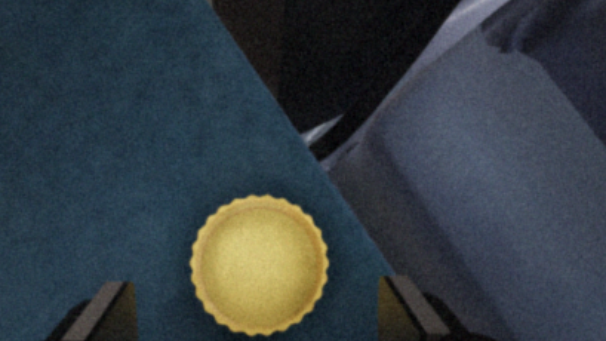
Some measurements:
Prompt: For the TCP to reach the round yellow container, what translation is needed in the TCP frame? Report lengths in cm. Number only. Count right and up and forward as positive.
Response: [-0.3, 0.3, 4.6]

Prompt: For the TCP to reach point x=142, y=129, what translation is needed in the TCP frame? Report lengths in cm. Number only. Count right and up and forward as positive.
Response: [-4.4, 4.4, 6.8]

